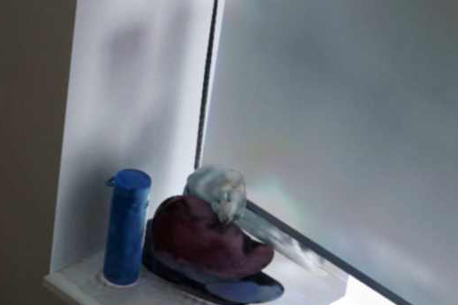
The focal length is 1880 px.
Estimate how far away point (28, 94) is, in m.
3.404
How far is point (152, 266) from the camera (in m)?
3.551
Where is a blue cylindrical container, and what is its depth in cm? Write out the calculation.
Position in the image: (131, 234)
Endpoints: (125, 285), (128, 168)
Apparent size = sqrt((128 - 125)**2 + (285 - 168)**2) = 117 px
Actual size ~ 22.9 cm
Distance = focal length * actual size / apparent size = 1880 * 22.9 / 117 = 368.0 cm
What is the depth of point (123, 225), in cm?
345.5
